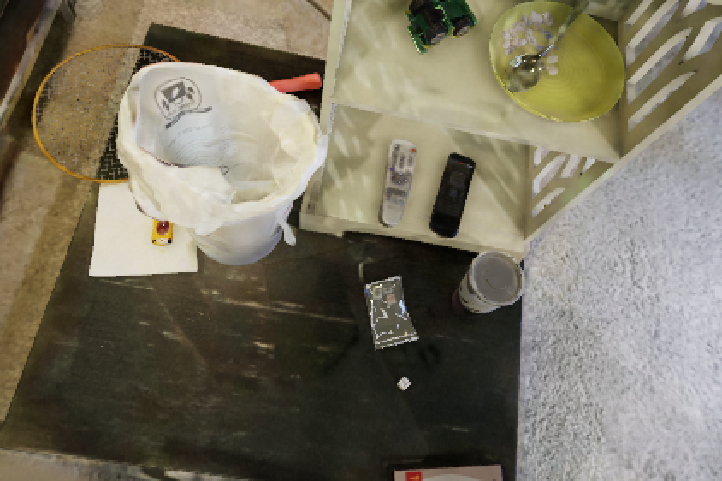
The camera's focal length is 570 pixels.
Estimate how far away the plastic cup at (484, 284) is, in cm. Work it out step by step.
Real size ≈ 8.9 cm
Edge pixels: (465, 273), (514, 302)
Size in the image = √((514 − 465)² + (302 − 273)²) = 57 px
Distance from the camera = focal length × real size / size in the image = 570 × 8.9 / 57 = 89.0 cm
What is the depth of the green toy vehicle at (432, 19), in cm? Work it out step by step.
Real size ≈ 8.2 cm
Edge pixels: (407, 31), (467, 4)
Size in the image = √((467 − 407)² + (31 − 4)²) = 66 px
Distance from the camera = focal length × real size / size in the image = 570 × 8.2 / 66 = 70.8 cm
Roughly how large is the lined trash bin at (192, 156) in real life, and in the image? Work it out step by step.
Real size ≈ 23.9 cm
Edge pixels: (118, 127), (311, 176)
Size in the image = √((311 − 118)² + (176 − 127)²) = 199 px
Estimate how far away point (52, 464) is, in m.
1.170
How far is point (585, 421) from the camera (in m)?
1.379
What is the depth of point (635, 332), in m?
1.494
